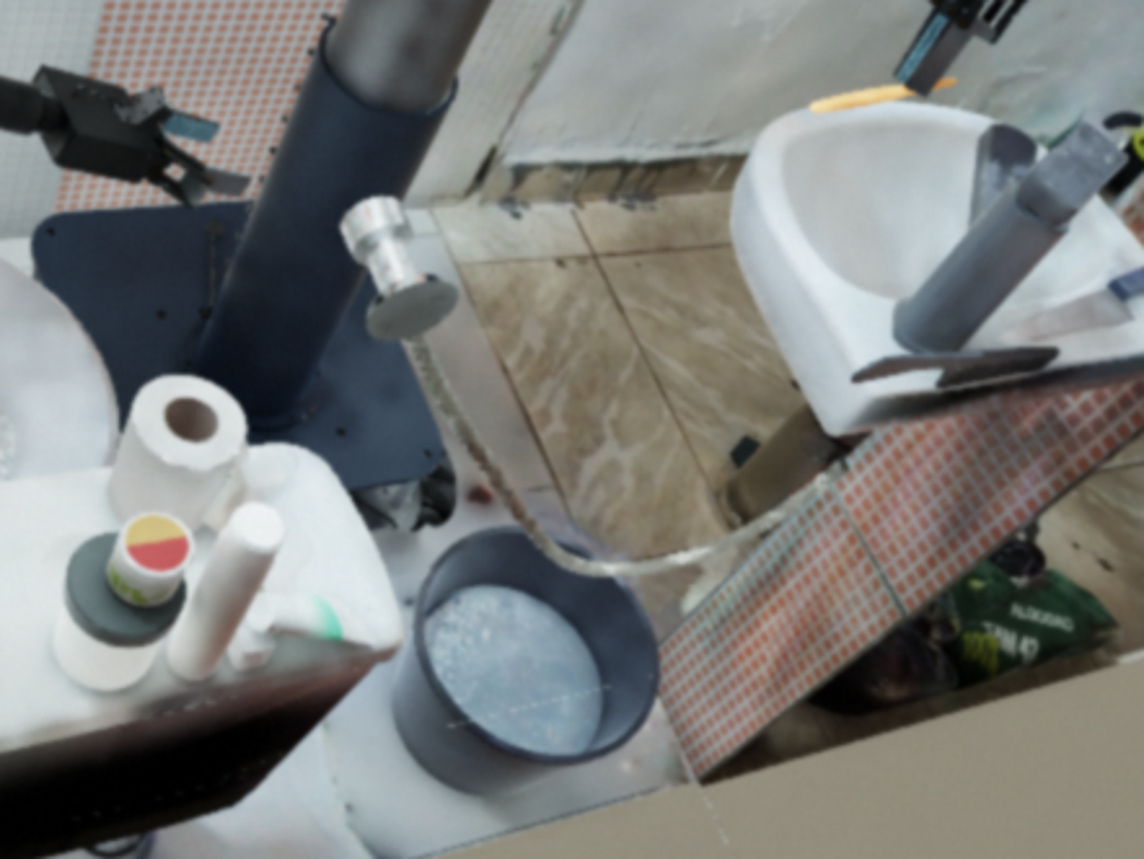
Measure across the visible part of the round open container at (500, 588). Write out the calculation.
Actual size ≈ 33.0 cm
Opposite edges: (414, 620), (636, 734)
Size in the image = √((636 - 414)² + (734 - 620)²) = 250 px
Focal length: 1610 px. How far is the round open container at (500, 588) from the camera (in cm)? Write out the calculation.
Distance = focal length × actual size / size in the image = 1610 × 33.0 / 250 = 212.5 cm
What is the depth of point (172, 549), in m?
1.18
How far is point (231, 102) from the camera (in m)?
2.39
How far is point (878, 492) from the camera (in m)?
1.97
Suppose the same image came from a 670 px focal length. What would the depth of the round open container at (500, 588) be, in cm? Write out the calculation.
Distance = focal length × actual size / size in the image = 670 × 33.0 / 250 = 88.4 cm
